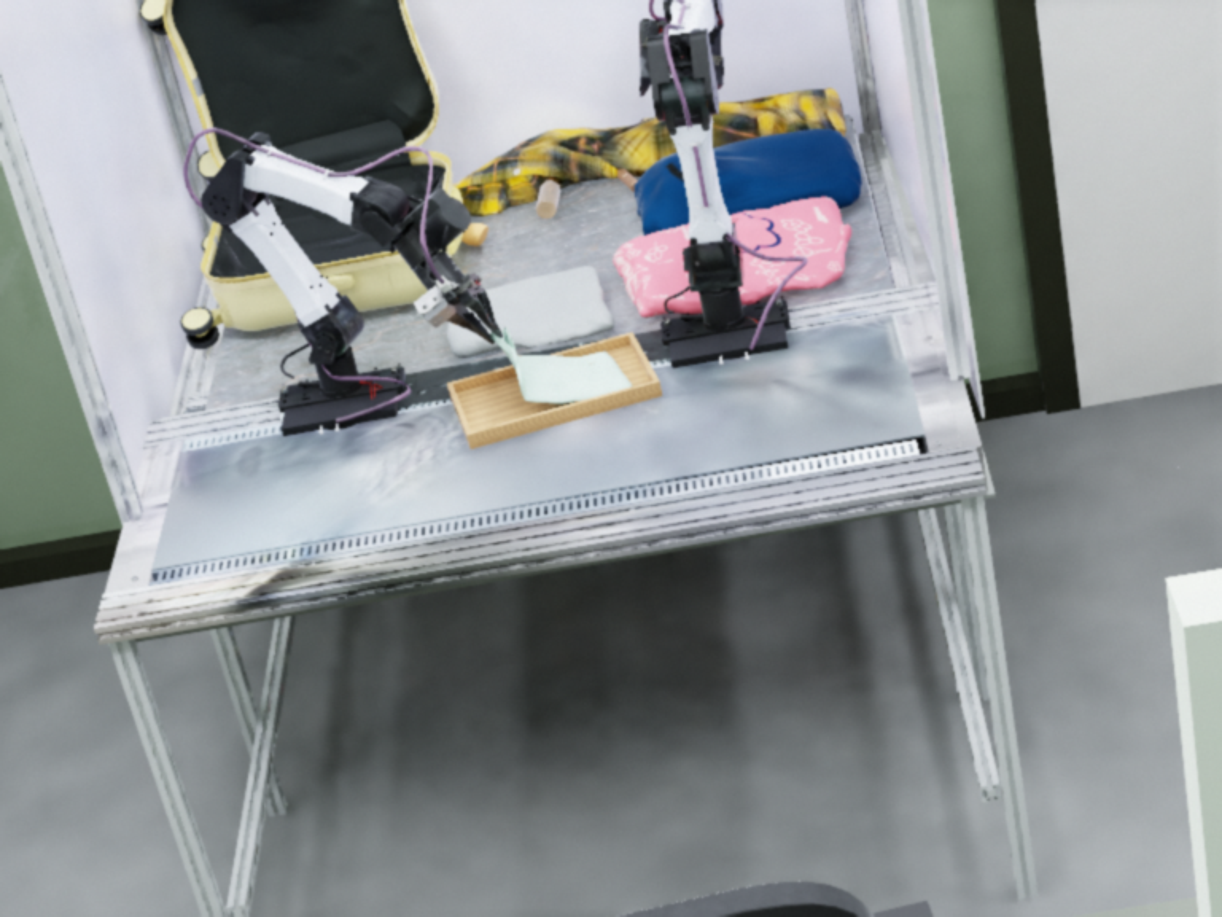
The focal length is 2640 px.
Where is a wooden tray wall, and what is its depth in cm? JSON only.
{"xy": [632, 392], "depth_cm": 395.1}
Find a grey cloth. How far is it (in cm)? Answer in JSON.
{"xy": [529, 319], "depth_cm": 424.5}
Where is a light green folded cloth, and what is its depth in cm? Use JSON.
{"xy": [548, 373], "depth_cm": 401.0}
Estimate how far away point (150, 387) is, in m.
4.26
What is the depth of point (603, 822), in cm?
435.7
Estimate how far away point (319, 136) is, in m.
4.67
